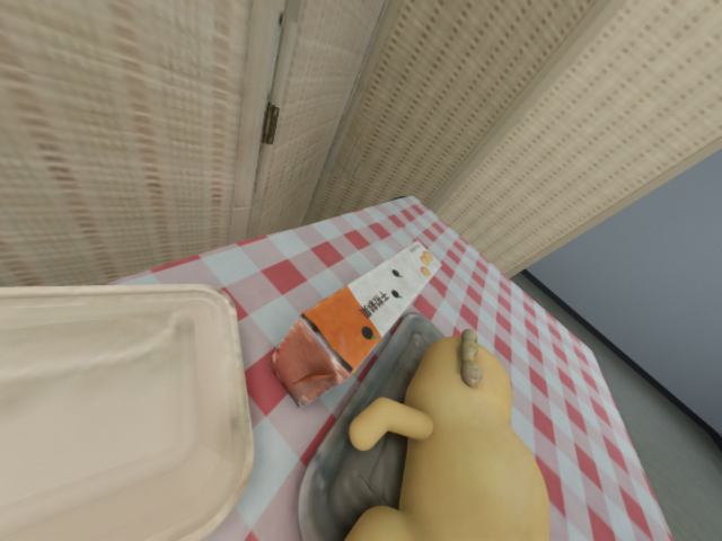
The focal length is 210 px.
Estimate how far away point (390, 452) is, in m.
0.198
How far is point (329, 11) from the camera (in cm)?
29.9
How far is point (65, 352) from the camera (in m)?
0.141
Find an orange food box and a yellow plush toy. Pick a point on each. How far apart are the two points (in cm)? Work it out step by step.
Orange food box: pixel (337, 333), depth ≈ 14.1 cm
Yellow plush toy: pixel (459, 426), depth ≈ 16.0 cm
Difference in the image plane ≈ 11.9 cm
Depth difference = 16.0 - 14.1 = 1.9 cm
Straight-line distance = √(difference in the image plane² + depth difference²) = √(11.9² + 1.9²) = 12.1 cm
